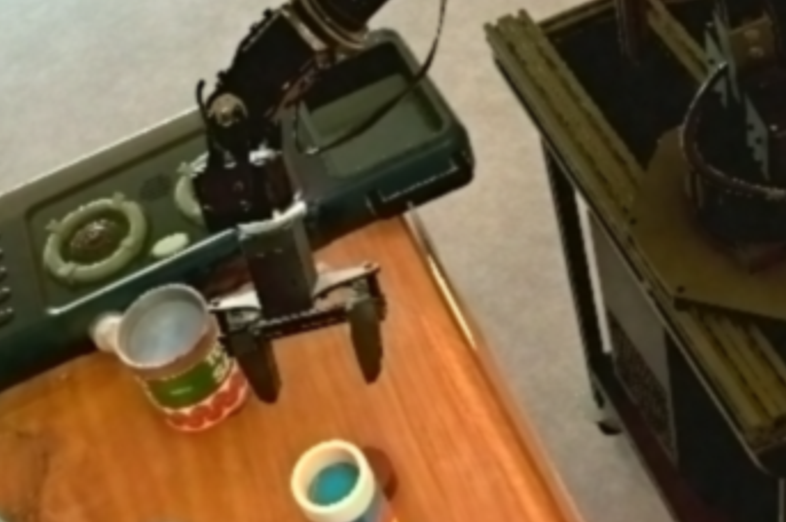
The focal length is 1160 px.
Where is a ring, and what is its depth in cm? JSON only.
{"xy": [338, 513], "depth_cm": 59.8}
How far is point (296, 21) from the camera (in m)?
0.585
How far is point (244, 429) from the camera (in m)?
0.811
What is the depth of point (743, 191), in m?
0.684
